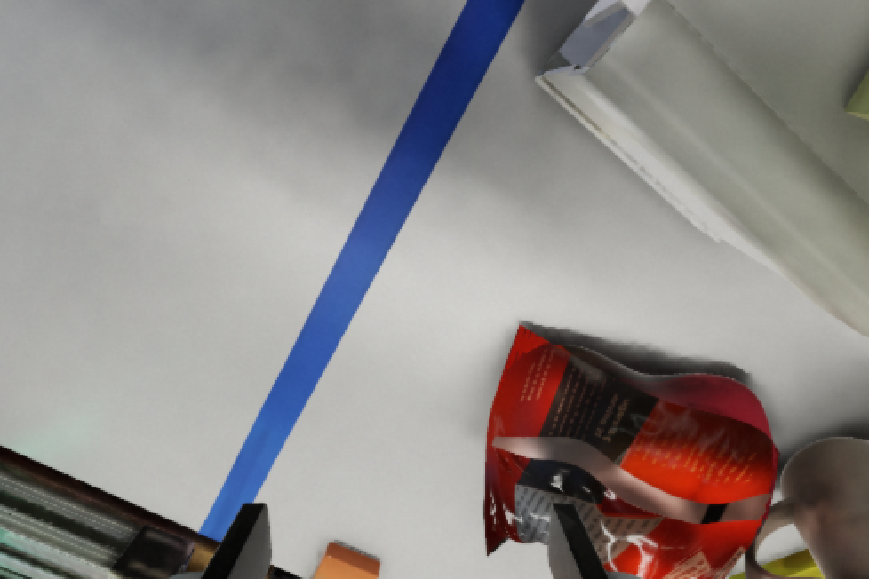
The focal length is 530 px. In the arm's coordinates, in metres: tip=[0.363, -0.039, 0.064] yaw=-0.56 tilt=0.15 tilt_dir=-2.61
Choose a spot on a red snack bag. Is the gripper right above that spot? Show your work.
Red snack bag: at (578, 420)
Where the gripper would land: (440, 327)
Error right in the image ≈ 0.075 m
Error up in the image ≈ -0.031 m
Image right, in the arm's axes = (cos(yaw), sin(yaw)) = (cos(-0.56), sin(-0.56)) = (0.847, -0.531)
Image up, in the arm's axes = (-sin(yaw), cos(yaw)) = (0.531, 0.847)
Move = error right · image right + error up · image up = 0.075 · (0.847, -0.531) + (-0.031) · (0.531, 0.847) = (0.047, -0.066) m
Goal = tip + move = (0.363, -0.039) + (0.047, -0.066) = (0.410, -0.105) m
Length of the move = √(0.047² + (-0.066)²) = 0.081 m
Lined up (within 0.02 m)? 0.081 ≥ 0.02, so no
